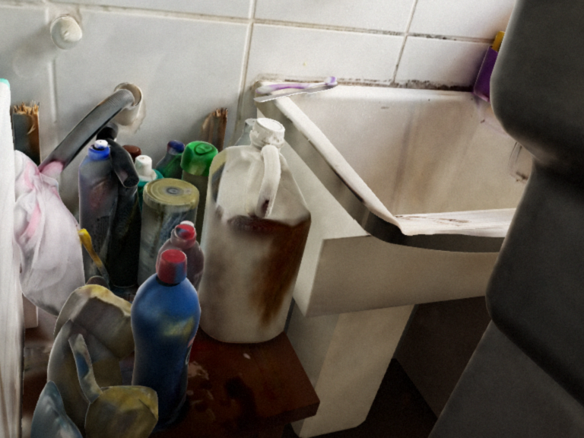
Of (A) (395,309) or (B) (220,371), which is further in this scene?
(A) (395,309)

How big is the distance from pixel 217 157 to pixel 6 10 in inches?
14.03

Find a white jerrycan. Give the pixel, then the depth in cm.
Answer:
[263, 195], 65.4 cm

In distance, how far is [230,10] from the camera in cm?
82.7

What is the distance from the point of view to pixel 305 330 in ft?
3.841

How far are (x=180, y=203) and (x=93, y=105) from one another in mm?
236

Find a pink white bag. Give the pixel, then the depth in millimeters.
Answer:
(46, 240), 676 millimeters

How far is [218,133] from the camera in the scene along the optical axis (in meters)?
0.911

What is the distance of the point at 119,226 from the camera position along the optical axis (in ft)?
2.531

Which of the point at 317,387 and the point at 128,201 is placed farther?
the point at 317,387

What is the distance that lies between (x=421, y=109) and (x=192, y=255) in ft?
1.977

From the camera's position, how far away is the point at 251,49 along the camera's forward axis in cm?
87.6

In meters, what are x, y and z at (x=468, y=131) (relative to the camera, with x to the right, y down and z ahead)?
(0.370, -0.185, 1.114)

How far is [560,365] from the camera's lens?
36.2 cm

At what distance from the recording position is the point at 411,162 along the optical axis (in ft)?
3.615

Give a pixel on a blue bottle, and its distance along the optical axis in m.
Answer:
[159, 308], 0.548 m

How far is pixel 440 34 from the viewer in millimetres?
1005

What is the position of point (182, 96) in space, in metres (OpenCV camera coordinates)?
(-0.187, -0.207, 0.874)

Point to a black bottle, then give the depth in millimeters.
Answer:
(123, 244), 786 millimeters

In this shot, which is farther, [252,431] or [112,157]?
[112,157]

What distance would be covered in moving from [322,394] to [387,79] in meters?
0.690
